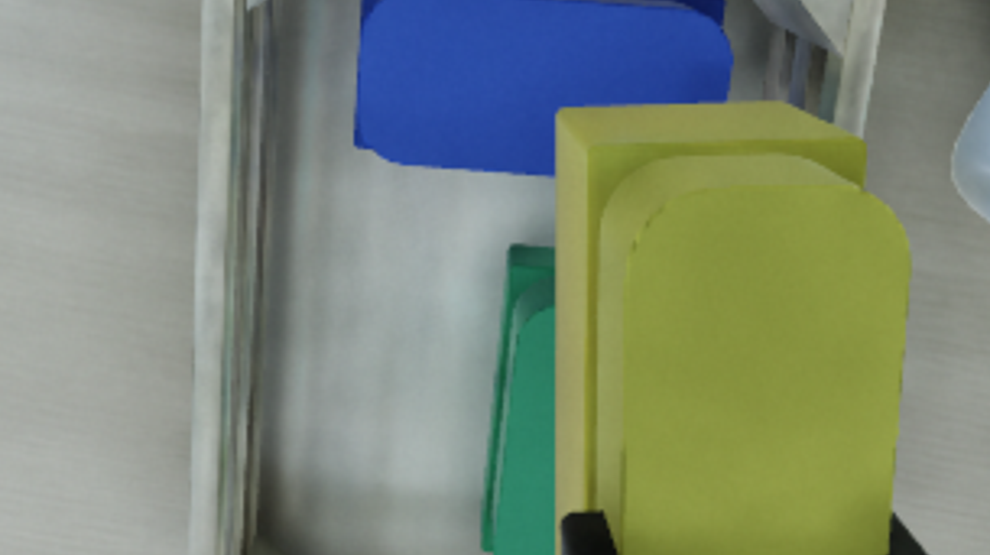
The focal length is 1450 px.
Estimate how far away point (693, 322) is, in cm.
14.5
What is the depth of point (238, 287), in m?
0.274
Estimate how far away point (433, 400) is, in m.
0.318
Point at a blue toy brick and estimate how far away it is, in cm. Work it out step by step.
Pixel: (491, 73)
Edges: (357, 59), (730, 89)
Span in the image = √((730 - 357)² + (89 - 59)²) = 374 px
Real span ≈ 6.0 cm
Depth = focal length · real span / span in the image = 1450 · 6.0 / 374 = 23.3 cm
